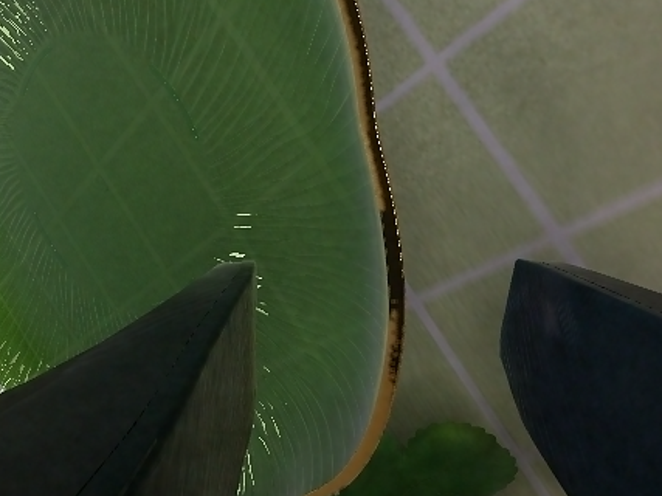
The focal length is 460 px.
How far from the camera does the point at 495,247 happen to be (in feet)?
0.374

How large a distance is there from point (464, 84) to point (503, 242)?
0.124ft

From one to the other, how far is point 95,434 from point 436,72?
0.328 feet

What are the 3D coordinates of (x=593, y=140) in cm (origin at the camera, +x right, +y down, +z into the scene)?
(5.3, -2.3, 9.8)

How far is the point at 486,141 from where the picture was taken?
106 millimetres

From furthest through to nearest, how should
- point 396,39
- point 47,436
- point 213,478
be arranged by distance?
1. point 396,39
2. point 213,478
3. point 47,436

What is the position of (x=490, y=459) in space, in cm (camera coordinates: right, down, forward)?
(3.6, 4.8, 11.5)

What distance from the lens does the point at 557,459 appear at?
70 millimetres

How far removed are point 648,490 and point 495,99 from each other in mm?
75

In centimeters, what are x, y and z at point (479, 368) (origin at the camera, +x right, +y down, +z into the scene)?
(3.8, 3.0, 12.7)

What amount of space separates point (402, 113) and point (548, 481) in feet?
0.331

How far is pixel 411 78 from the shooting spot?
108 mm

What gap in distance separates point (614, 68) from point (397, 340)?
2.65 inches

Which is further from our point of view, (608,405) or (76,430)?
(608,405)

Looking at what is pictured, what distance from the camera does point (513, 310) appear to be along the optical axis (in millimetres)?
80

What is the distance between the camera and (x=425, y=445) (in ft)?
0.411

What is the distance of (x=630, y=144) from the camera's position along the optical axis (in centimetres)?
9.6

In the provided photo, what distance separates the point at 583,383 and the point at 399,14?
0.271 feet

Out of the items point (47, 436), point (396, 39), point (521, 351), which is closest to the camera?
point (47, 436)

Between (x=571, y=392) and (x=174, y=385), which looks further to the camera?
(x=571, y=392)

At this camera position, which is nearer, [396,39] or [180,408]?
[180,408]

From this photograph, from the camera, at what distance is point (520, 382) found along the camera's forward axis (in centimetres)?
7.8

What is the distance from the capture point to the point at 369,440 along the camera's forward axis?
9.7cm
